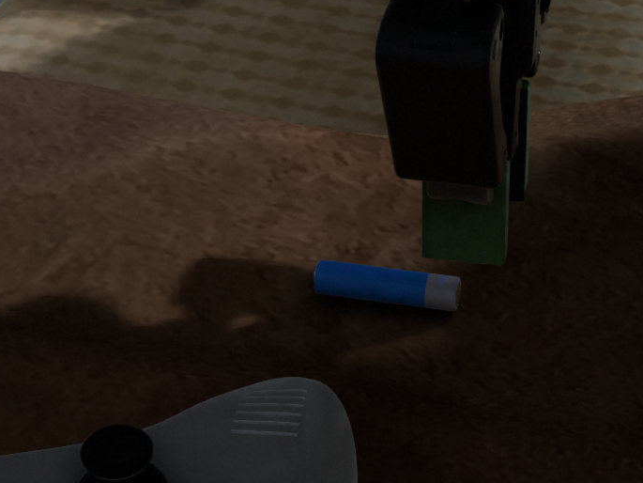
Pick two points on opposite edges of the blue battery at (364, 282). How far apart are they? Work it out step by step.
Physical size: about 4.5 cm
Edge pixels: (313, 276), (459, 294)
Size in pixels = sqrt((459 - 313)^2 + (294 - 276)^2) = 147 px
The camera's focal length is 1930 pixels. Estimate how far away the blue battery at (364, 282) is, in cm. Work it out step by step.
Depth = focal length * physical size / size in pixels = 1930 * 4.5 / 147 = 59.1 cm
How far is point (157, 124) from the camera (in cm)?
66.5
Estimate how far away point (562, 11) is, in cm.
87.3
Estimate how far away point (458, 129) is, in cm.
46.7
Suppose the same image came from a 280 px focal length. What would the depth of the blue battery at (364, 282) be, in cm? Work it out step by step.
Depth = focal length * physical size / size in pixels = 280 * 4.5 / 147 = 8.6 cm
